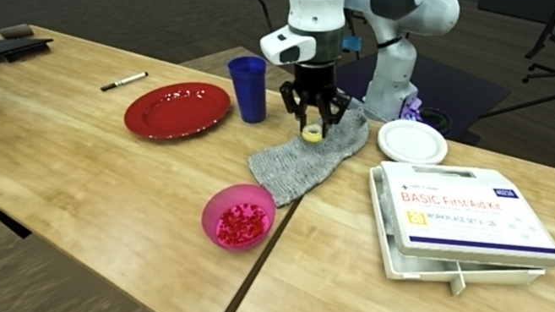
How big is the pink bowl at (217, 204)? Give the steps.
Real span ≈ 12.2 cm
Opposite edges: (213, 242), (265, 190)
Apparent span = √((265 − 213)² + (242 − 190)²) = 74 px
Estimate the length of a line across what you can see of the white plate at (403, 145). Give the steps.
Real span ≈ 15.5 cm
Opposite edges: (377, 139), (446, 144)
Apparent span = √((446 − 377)² + (144 − 139)²) = 69 px
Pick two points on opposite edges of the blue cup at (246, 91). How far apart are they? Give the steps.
Real span ≈ 16.4 cm
Opposite edges: (246, 56), (247, 123)
Apparent span = √((247 − 246)² + (123 − 56)²) = 67 px
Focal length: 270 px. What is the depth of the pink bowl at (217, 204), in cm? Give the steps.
Depth = focal length × real span ÷ apparent span = 270 × 12.2 ÷ 74 = 44.5 cm
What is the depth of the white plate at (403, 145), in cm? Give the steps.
Depth = focal length × real span ÷ apparent span = 270 × 15.5 ÷ 69 = 60.7 cm
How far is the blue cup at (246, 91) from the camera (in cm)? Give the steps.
Depth = focal length × real span ÷ apparent span = 270 × 16.4 ÷ 67 = 66.1 cm
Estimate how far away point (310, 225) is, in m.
0.484
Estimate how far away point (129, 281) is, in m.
0.405
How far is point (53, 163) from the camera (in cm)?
58.4
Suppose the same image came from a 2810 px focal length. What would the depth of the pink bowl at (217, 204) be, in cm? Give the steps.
Depth = focal length × real span ÷ apparent span = 2810 × 12.2 ÷ 74 = 463.3 cm
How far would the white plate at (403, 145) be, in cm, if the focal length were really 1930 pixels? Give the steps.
Depth = focal length × real span ÷ apparent span = 1930 × 15.5 ÷ 69 = 433.6 cm
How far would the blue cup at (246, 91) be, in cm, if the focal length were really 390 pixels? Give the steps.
Depth = focal length × real span ÷ apparent span = 390 × 16.4 ÷ 67 = 95.5 cm
